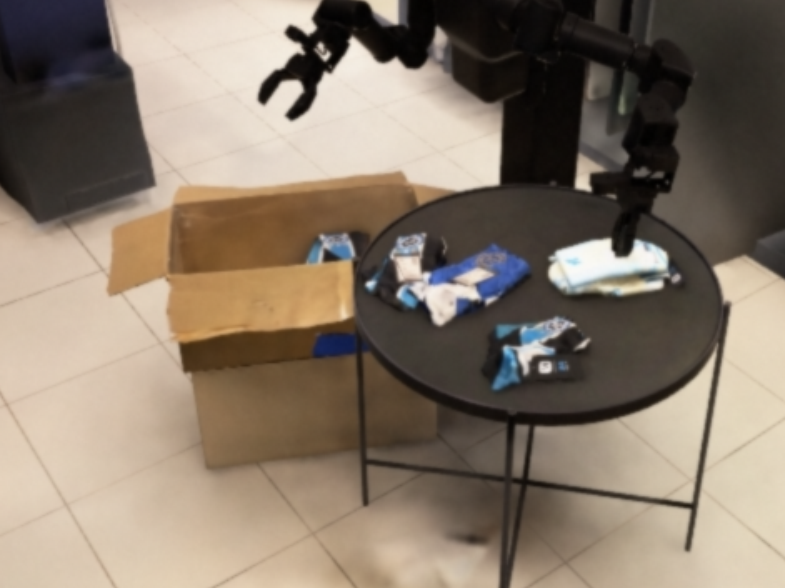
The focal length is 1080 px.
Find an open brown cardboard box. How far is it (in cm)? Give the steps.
Position in the image: (232, 235)
Opposite edges: (277, 185), (290, 359)
Apparent span = sqrt((290 - 277)^2 + (359 - 185)^2) = 174 px
Real span ≈ 46.7 cm
Distance = focal length * real span / apparent span = 1080 * 46.7 / 174 = 289.9 cm
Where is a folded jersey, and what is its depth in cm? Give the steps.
Position in the image: (505, 363)
Opposite edges: (486, 359), (591, 342)
Apparent span = sqrt((591 - 486)^2 + (359 - 342)^2) = 106 px
Real span ≈ 21.6 cm
Distance = focal length * real span / apparent span = 1080 * 21.6 / 106 = 220.1 cm
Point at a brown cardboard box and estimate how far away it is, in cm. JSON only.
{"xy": [305, 417], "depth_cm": 285.6}
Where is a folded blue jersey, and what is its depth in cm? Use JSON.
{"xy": [490, 265], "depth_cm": 235.4}
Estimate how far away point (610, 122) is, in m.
3.83
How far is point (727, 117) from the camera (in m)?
3.33
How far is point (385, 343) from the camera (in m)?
2.17
